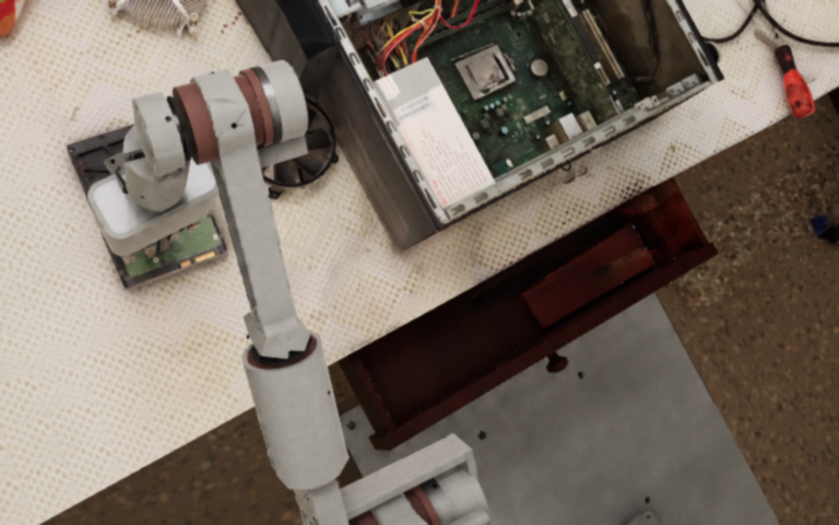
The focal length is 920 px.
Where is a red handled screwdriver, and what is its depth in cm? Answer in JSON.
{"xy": [792, 81], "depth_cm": 109.8}
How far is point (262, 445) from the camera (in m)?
1.631
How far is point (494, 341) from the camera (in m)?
1.029
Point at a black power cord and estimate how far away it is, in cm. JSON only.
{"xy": [806, 41], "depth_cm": 112.0}
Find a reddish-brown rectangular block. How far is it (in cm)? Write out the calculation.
Location: (601, 277)
Opposite edges: (574, 258), (597, 297)
Size in the image = √((597 - 574)² + (297 - 258)²) = 45 px
Actual size ≈ 5.2 cm
Distance = focal length · actual size / size in the image = 920 · 5.2 / 45 = 106.3 cm
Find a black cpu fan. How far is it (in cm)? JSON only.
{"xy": [318, 139], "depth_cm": 91.7}
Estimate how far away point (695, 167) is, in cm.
200.0
